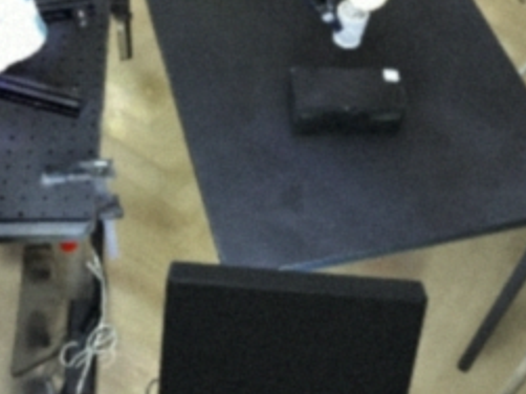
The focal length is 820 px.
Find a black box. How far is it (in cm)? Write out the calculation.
Position in the image: (330, 84)
Opposite edges: (295, 90), (402, 90)
Apparent span = 402 - 295 = 107 px
Physical span ≈ 19.4 cm
Depth = focal length × physical span / apparent span = 820 × 19.4 / 107 = 148.7 cm
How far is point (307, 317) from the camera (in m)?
0.851
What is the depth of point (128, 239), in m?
2.107
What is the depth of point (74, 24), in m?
1.488
